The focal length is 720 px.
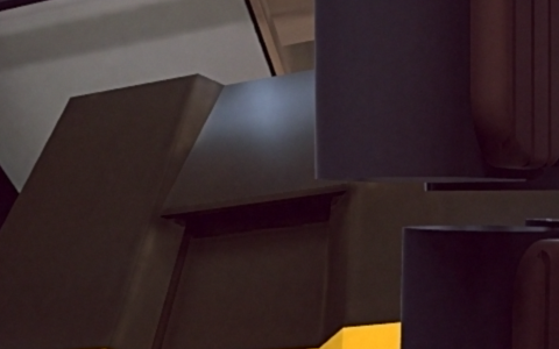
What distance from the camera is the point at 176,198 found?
9.51 inches

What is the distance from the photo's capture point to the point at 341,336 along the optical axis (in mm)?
178

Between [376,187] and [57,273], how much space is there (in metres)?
0.103

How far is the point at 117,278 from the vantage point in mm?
218

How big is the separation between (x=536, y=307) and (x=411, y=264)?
12 millimetres

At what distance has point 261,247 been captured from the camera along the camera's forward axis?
0.229 m

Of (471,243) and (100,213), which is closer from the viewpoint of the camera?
(471,243)

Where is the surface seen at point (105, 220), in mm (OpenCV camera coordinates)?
(-58, 15, 241)

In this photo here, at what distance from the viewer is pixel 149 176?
252 millimetres

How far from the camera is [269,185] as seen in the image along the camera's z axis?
0.232m

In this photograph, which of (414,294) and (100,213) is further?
(100,213)

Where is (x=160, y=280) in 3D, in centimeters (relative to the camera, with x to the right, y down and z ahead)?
(-3.6, 3.3, 22.0)

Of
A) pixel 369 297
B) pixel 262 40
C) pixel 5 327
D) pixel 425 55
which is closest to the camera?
pixel 425 55

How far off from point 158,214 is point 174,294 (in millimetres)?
29

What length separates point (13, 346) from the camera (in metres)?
0.210

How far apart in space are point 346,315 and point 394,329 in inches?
0.55

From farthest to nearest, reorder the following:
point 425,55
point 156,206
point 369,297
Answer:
point 156,206 > point 369,297 > point 425,55

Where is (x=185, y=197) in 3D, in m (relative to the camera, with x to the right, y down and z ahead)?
(-0.031, 0.008, 0.241)

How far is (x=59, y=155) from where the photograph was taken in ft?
0.915

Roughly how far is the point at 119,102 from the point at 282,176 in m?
0.094

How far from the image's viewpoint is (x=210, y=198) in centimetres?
23.6

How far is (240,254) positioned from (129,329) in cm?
4.3

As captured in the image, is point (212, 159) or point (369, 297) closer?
point (369, 297)
